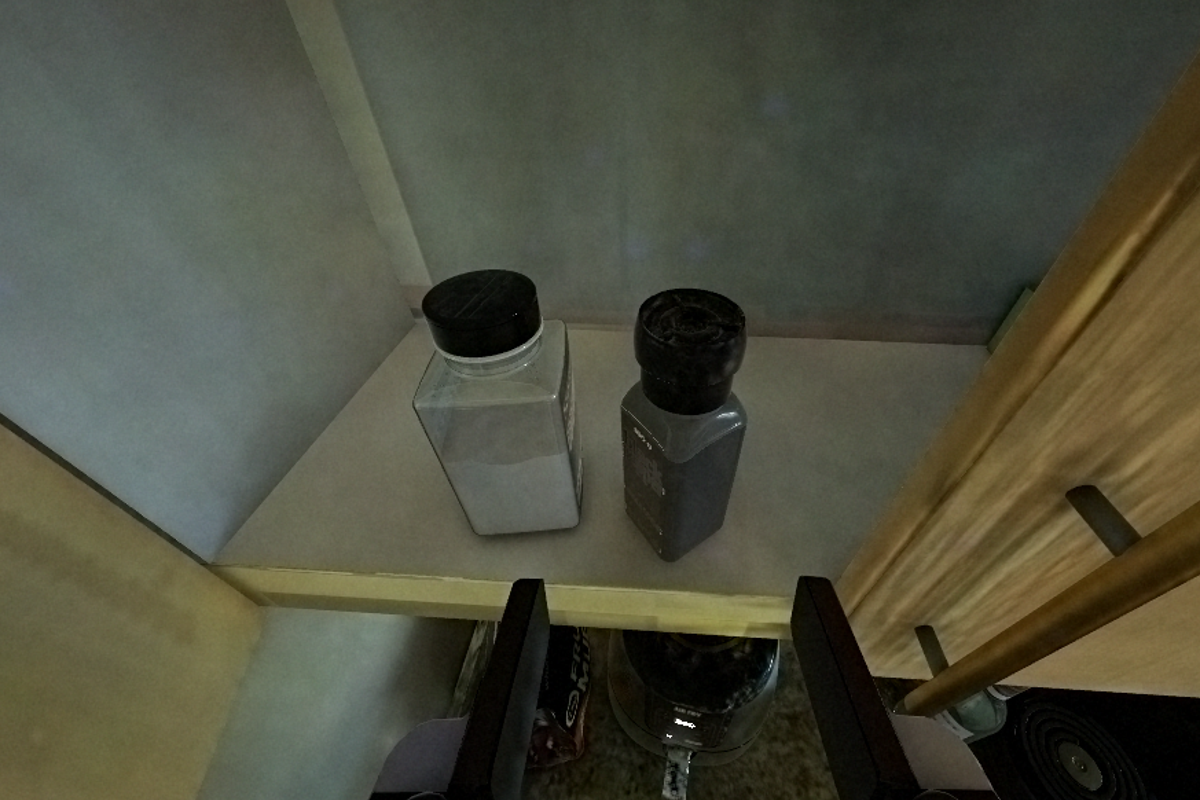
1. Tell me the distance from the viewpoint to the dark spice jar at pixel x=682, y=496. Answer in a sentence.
Seen from the camera, the dark spice jar at pixel x=682, y=496 lies at a depth of 8.7 inches.
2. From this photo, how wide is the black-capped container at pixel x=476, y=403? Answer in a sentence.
The black-capped container at pixel x=476, y=403 has a width of 3.3 inches.
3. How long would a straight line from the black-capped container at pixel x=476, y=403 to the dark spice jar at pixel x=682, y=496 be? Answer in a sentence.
The distance separating the black-capped container at pixel x=476, y=403 and the dark spice jar at pixel x=682, y=496 is roughly 4.6 inches.
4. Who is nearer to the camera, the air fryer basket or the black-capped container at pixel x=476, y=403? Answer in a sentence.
Between the black-capped container at pixel x=476, y=403 and the air fryer basket, the nearer to the camera turns out to be the black-capped container.
